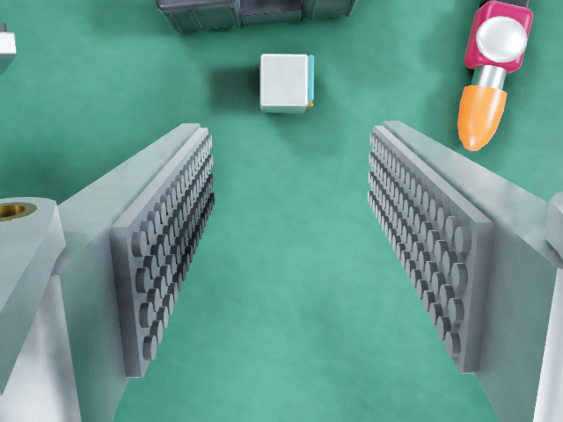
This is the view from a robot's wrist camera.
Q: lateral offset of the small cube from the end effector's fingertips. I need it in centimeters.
0.2 centimetres to the right
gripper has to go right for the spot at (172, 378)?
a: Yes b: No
b
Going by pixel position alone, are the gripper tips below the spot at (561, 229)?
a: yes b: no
b
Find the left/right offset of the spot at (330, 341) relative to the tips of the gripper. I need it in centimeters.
1.5 centimetres to the right
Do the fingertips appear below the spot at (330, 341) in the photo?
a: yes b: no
b
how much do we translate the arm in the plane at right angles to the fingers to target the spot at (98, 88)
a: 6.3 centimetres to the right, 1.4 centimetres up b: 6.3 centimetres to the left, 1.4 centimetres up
b
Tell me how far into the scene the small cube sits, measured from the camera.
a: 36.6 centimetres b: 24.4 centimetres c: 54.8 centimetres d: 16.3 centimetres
d
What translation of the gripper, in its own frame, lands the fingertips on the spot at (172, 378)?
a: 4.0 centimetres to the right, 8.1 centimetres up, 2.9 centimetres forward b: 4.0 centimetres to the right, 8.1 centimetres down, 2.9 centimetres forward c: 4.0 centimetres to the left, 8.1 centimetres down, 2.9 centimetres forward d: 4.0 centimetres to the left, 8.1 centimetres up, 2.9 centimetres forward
c
